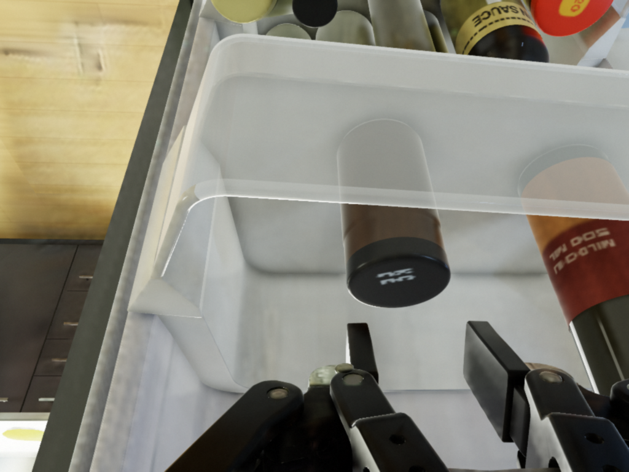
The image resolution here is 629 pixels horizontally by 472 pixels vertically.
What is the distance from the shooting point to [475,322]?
0.157m

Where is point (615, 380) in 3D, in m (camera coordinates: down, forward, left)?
(0.063, 0.204, -0.131)

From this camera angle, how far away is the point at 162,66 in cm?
41.9

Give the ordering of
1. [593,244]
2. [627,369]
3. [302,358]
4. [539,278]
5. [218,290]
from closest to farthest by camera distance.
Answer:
[627,369] < [593,244] < [218,290] < [302,358] < [539,278]

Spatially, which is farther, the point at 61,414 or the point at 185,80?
the point at 185,80

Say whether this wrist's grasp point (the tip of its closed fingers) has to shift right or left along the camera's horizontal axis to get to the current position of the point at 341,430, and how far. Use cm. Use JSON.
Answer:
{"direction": "left", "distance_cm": 2.8}

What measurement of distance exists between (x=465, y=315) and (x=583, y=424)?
28.2 cm

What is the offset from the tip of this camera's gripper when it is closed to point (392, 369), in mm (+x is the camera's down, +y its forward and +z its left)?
(57, 172, -21)

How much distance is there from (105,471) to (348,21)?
43.3 centimetres

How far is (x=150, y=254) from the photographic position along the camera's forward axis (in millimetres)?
221

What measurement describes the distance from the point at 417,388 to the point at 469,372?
0.604 ft

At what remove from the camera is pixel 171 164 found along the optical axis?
0.254 m

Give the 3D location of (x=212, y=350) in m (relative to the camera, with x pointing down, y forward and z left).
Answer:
(0.065, 0.266, 0.058)

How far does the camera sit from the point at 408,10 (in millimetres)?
405

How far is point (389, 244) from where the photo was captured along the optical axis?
204 mm

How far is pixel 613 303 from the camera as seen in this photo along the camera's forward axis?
21.6 centimetres

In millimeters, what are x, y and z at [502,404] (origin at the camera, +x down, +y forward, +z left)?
(46, 129, -52)

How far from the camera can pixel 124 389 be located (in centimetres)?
20.5

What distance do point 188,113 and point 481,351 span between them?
9.86 inches

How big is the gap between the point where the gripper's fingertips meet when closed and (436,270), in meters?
0.054

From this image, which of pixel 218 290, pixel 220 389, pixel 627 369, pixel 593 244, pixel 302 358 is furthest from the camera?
pixel 302 358

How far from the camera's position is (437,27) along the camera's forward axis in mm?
471

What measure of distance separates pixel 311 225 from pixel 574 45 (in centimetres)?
31.7

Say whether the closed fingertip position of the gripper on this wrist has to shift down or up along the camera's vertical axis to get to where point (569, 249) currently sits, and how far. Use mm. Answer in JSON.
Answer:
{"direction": "up", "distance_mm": 32}

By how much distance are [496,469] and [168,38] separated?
0.440 metres

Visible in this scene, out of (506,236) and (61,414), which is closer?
(61,414)

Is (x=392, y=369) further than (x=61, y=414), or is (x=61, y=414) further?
(x=392, y=369)
